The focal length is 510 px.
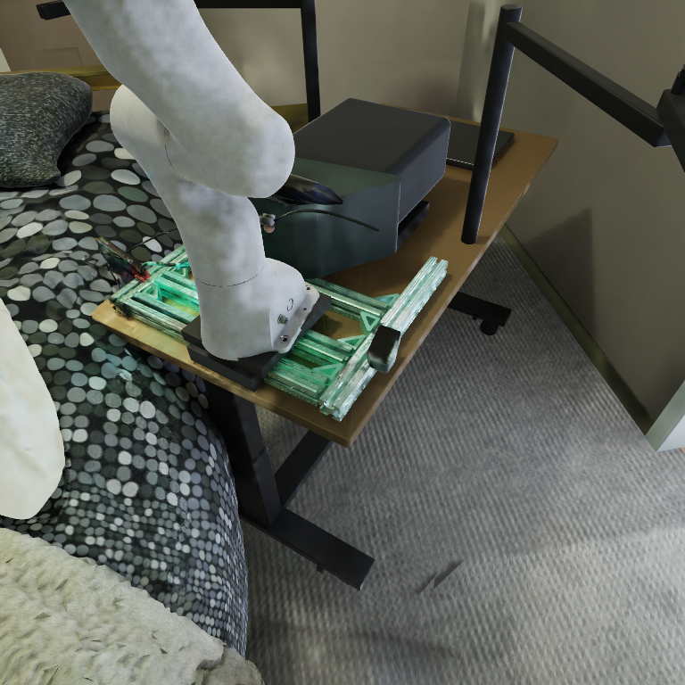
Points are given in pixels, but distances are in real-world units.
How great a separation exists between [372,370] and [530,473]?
92.0 cm

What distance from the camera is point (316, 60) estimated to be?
122.8 centimetres

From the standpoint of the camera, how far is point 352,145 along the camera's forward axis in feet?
3.42

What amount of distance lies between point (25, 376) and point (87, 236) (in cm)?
41.4

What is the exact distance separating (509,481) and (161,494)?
41.74 inches

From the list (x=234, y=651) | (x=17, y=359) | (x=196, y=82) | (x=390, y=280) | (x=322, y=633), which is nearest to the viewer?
(x=196, y=82)

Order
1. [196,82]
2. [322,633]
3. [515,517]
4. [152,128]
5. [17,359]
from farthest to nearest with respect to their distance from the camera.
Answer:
[515,517] → [322,633] → [17,359] → [152,128] → [196,82]

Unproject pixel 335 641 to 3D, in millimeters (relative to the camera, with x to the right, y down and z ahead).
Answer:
(-16, 719, 1221)

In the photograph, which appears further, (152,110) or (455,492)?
(455,492)

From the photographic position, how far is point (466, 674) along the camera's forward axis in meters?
1.17

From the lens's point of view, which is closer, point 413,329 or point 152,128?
point 152,128

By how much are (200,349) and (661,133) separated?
2.289 feet

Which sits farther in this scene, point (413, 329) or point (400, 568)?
point (400, 568)

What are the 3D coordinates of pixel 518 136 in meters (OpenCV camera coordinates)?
(0.514, -0.600, 1.482)

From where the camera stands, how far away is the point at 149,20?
0.46m

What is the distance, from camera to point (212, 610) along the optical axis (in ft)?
2.56

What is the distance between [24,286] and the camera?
980 millimetres

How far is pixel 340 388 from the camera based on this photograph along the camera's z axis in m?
0.81

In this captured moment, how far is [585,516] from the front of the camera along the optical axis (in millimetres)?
1429

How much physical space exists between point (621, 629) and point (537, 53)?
4.202 ft

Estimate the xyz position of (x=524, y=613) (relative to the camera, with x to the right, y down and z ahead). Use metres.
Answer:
(0.452, 0.671, 1.259)

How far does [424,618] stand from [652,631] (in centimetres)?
54.8

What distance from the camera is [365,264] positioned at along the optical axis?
106.8 centimetres
